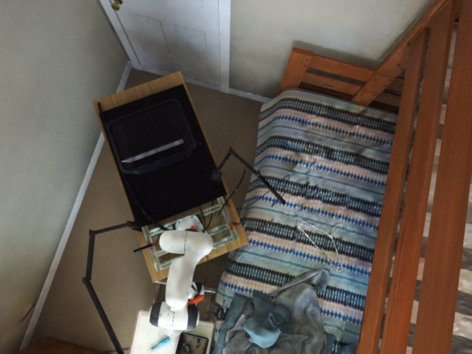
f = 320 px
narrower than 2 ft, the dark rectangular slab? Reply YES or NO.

YES

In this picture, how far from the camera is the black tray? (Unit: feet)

Around 6.3 ft

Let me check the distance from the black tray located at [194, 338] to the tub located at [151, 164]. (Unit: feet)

Around 3.5 ft

